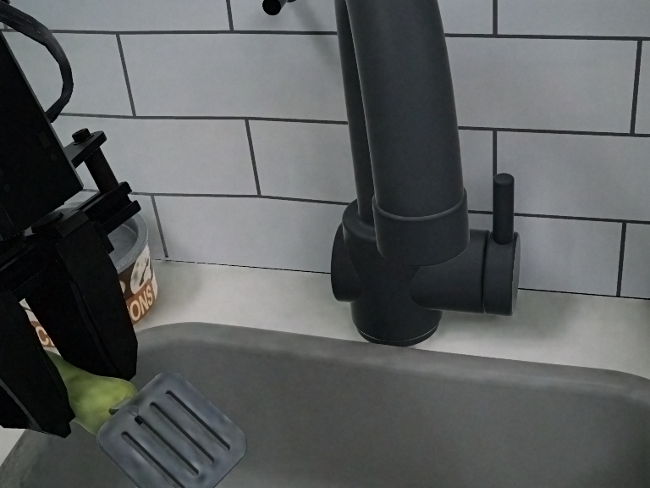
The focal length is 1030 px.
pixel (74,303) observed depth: 0.298 meters
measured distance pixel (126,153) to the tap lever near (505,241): 0.167 meters
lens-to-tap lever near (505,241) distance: 0.377 meters
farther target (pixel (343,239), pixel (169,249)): pixel (169,249)
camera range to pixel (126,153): 0.439 meters
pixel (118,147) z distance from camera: 0.438 meters
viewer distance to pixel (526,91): 0.376 meters
